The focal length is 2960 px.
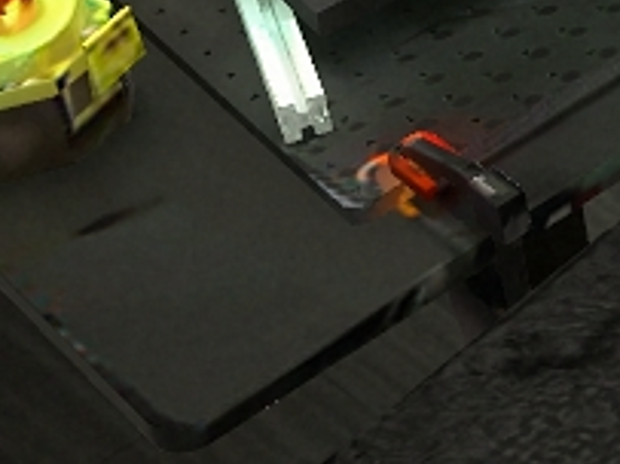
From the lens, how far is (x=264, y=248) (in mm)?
1523

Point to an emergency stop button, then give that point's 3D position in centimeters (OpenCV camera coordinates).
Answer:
(7,29), at (-15.6, -10.5, 155.7)

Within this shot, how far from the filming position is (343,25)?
61.92 inches

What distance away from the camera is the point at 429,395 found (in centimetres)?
136.8

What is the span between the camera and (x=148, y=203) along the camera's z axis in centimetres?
156.5

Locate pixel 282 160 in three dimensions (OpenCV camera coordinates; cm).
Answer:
(-1.4, -3.8, 156.5)

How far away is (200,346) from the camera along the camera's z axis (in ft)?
4.86

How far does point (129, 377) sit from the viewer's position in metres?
1.48

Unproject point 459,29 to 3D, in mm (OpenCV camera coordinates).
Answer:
(81, -110, 1600)

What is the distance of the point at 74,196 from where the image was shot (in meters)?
1.58

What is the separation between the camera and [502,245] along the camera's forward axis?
148.5 centimetres
